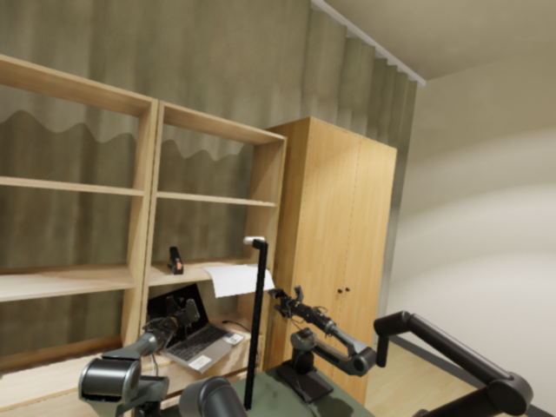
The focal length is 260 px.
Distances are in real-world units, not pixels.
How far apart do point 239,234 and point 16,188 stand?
106.2cm

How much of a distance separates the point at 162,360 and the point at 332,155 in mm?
1219

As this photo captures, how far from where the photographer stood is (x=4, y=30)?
39.51 inches

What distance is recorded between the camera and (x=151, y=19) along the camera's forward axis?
4.249ft

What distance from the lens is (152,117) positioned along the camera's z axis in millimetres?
927

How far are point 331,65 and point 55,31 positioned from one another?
66.09 inches

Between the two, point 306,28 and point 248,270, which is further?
point 306,28

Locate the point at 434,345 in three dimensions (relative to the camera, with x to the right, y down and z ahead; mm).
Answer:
(410, 358, 670)

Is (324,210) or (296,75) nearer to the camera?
(324,210)

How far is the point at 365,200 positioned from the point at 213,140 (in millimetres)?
980

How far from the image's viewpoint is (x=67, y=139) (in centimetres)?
111.9

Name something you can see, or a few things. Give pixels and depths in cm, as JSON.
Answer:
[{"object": "black stapler", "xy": [174, 268], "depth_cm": 108.6}, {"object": "white paper", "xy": [247, 279], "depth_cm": 119.0}]

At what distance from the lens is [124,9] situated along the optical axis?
1193 millimetres

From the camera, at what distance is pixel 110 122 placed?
1.22 metres

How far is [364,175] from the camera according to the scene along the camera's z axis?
1.53 m

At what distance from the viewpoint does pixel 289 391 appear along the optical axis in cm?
97.0

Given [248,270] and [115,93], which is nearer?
[115,93]

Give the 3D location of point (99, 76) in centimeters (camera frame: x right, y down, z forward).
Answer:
(-81.8, -60.3, 117.3)
